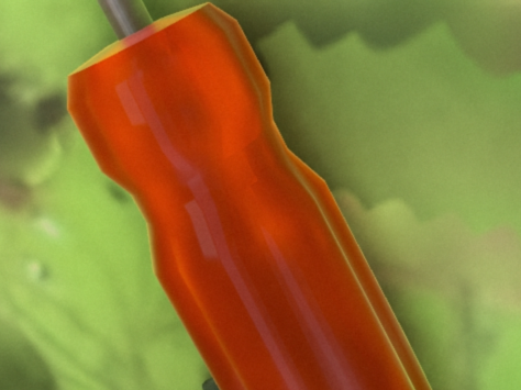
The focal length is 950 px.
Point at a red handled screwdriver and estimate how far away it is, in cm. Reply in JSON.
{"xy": [281, 252], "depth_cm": 14.1}
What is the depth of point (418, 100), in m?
0.161
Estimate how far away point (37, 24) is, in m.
0.162
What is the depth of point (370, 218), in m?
0.169
